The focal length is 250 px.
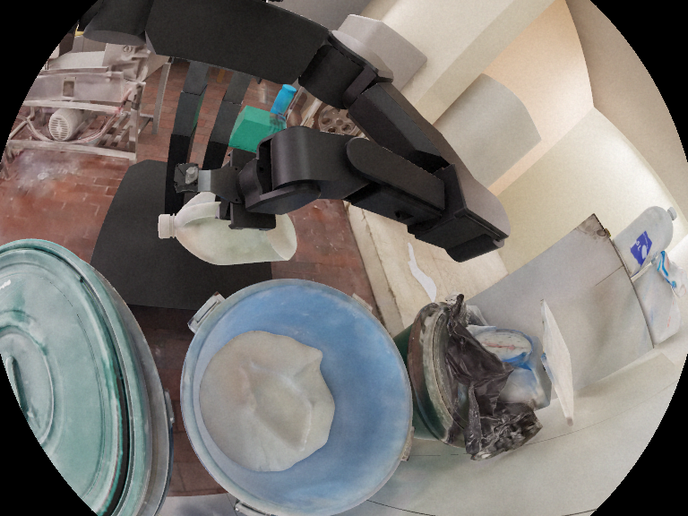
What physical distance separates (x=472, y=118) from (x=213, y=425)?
1839 mm

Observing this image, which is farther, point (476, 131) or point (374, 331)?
point (476, 131)

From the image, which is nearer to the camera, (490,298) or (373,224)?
(490,298)

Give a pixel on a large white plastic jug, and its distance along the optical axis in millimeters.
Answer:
(619,241), 429 millimeters

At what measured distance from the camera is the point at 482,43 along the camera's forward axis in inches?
33.10

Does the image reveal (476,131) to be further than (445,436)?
Yes

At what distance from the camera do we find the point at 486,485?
29.1 cm

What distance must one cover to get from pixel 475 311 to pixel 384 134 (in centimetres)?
75.1

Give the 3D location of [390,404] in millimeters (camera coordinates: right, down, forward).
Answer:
(108, 344, 500)

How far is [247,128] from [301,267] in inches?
38.55

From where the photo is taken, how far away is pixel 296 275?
3.752 feet

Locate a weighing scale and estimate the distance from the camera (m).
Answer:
[537, 384], 0.413 m

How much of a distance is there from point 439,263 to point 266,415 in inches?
58.58

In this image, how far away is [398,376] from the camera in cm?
51.0

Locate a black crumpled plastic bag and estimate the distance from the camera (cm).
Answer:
(501, 427), 40.5 cm

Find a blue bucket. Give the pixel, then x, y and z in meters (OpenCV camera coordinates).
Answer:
(328,323), at (-0.040, 0.166, 0.605)

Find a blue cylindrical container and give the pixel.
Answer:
[283, 98]

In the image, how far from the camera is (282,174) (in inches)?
8.39

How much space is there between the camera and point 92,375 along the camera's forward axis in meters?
0.16

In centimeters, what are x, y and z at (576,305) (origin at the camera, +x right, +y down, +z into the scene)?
(76.2, 15.4, 53.9)

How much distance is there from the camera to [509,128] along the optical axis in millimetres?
1155

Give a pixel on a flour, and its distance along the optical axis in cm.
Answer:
(262,405), 59.1 cm

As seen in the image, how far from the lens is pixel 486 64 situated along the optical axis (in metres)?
0.96
